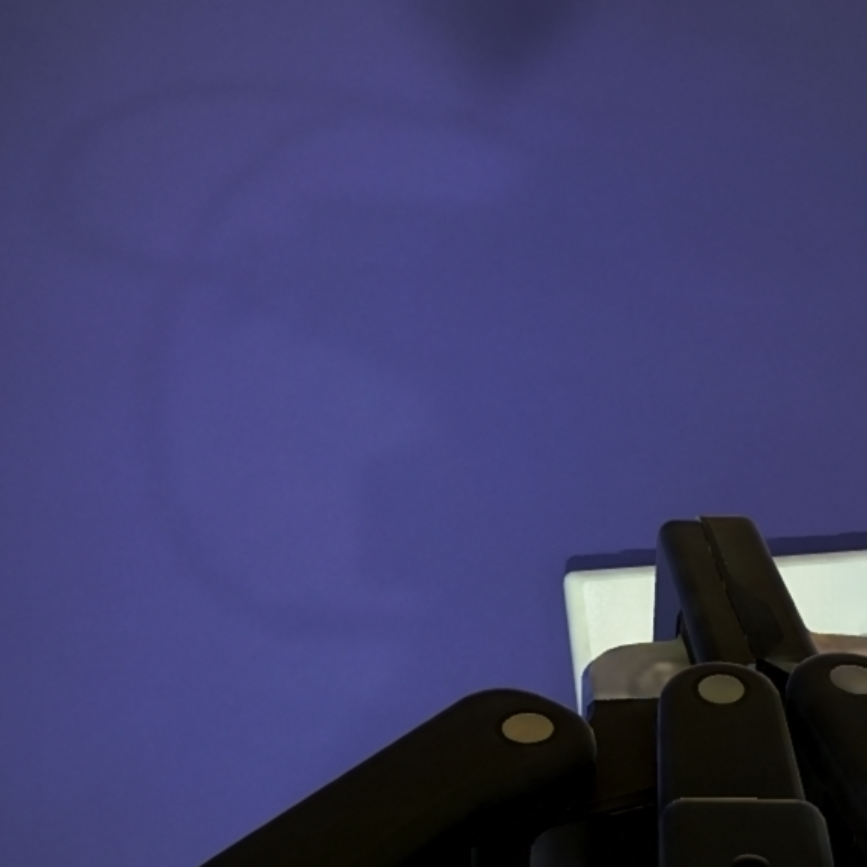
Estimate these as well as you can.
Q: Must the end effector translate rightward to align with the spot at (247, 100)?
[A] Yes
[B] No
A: B
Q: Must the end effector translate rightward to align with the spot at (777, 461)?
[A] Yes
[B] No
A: A
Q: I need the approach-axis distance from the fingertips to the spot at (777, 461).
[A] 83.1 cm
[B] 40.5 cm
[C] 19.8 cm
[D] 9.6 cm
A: C
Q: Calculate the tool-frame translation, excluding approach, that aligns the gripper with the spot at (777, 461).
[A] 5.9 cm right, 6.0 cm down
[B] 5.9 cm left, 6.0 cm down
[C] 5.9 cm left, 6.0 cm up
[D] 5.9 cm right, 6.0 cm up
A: A
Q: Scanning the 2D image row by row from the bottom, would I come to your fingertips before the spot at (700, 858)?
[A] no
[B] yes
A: A
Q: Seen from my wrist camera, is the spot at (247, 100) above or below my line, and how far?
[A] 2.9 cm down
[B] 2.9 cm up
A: B
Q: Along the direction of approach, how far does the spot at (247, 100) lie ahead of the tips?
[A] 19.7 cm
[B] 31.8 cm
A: B
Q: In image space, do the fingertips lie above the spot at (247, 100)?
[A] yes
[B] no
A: B
